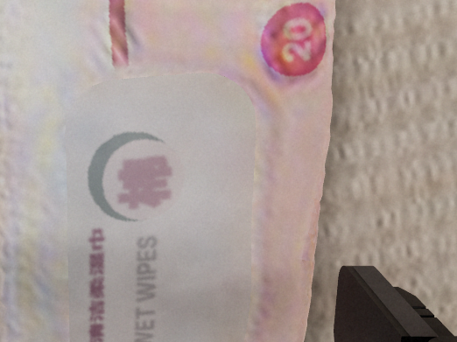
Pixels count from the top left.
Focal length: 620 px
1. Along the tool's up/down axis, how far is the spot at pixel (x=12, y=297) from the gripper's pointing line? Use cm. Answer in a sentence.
The spot at pixel (x=12, y=297) is 0.8 cm down.
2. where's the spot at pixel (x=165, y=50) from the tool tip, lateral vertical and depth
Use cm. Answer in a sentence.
The fingertips need to go 0.2 cm right, 5.8 cm up and 1.2 cm forward.
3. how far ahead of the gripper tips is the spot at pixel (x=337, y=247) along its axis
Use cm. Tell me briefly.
About 3.7 cm along the axis.
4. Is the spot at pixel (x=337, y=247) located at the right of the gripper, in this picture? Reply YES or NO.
YES
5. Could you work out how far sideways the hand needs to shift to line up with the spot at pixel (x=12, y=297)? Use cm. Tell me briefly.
Roughly 3.9 cm left.
